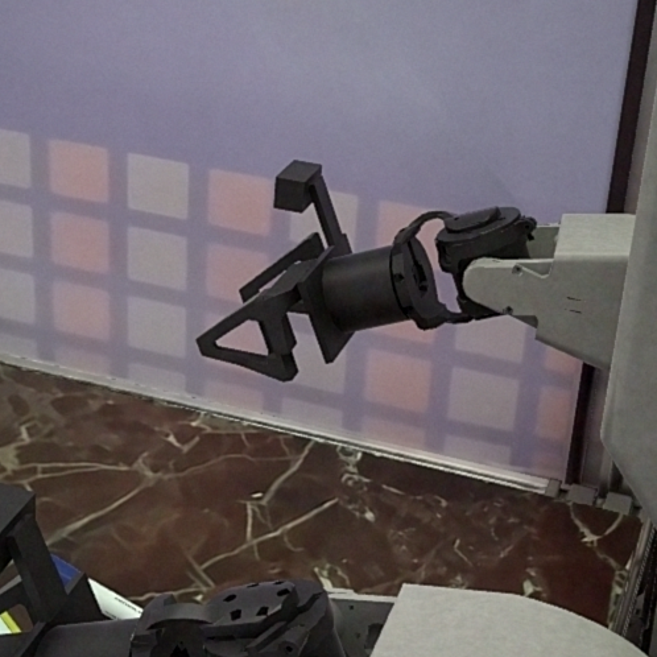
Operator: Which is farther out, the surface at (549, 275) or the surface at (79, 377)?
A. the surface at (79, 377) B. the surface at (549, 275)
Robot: A
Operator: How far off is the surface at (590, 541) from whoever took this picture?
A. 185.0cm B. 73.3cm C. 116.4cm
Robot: C
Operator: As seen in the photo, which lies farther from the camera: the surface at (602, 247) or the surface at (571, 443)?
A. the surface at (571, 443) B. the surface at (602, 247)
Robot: A
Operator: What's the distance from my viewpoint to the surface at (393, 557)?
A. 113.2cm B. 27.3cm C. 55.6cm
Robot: A
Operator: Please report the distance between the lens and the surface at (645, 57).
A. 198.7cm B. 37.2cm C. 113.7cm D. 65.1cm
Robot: C
